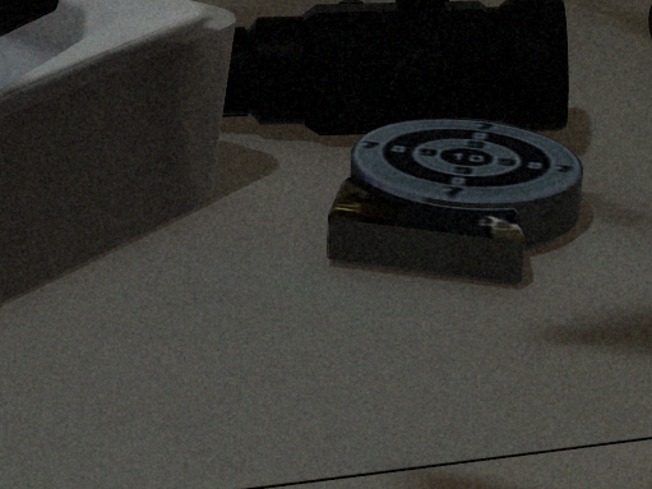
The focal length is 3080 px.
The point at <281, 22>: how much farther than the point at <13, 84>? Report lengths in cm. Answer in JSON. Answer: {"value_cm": 8.6}
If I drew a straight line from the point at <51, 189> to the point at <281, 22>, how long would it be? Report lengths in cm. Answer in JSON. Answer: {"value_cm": 9.6}
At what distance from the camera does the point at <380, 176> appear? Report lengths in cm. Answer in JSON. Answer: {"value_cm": 57.2}
